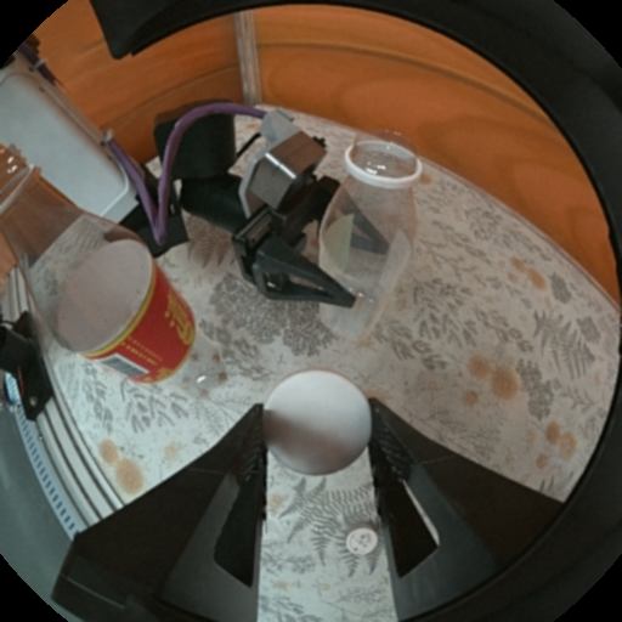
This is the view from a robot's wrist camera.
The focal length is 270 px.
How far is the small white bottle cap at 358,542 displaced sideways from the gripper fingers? right by 4.0 centimeters
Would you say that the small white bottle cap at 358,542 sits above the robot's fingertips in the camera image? no
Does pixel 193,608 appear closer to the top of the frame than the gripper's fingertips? no
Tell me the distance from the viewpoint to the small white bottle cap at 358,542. 17.5 centimeters
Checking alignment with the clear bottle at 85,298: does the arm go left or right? left
